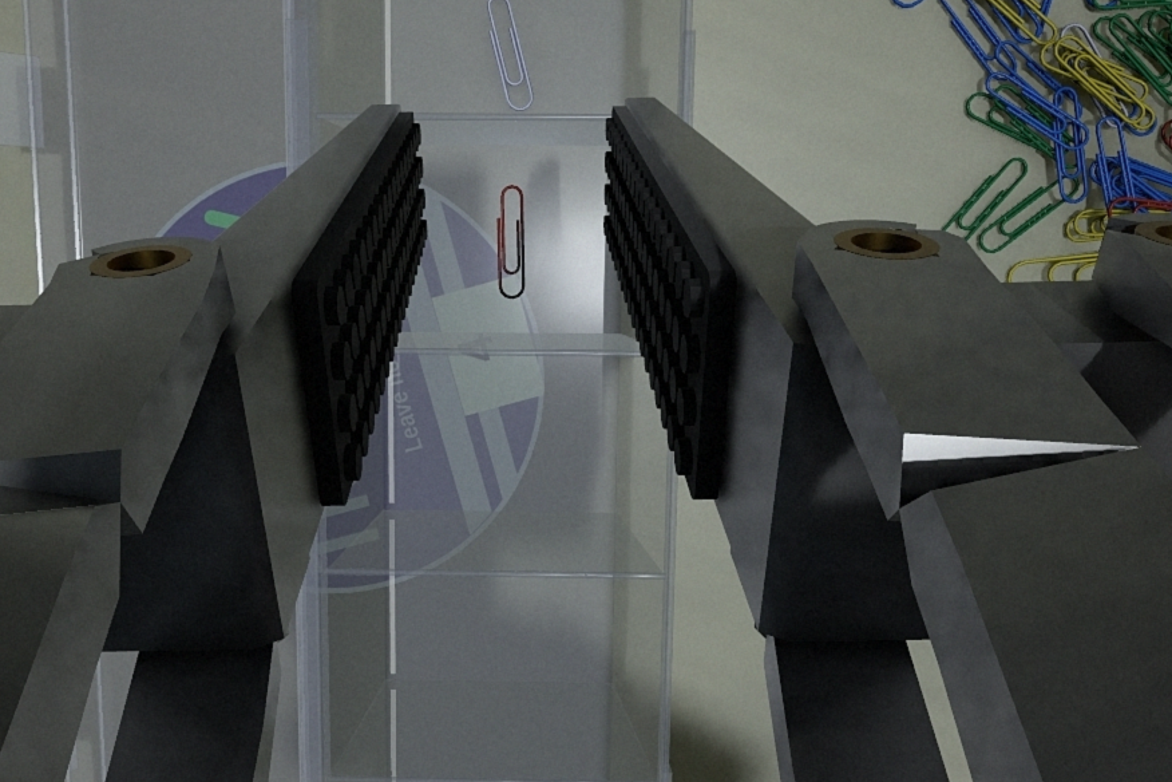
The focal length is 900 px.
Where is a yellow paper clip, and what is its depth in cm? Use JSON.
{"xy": [1108, 75], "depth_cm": 24.3}
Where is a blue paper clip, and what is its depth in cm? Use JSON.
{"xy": [1108, 188], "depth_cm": 24.7}
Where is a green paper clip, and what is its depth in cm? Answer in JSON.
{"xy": [1136, 59], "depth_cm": 24.8}
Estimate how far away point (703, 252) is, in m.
0.071
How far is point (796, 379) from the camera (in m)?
0.054
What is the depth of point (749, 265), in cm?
6.5
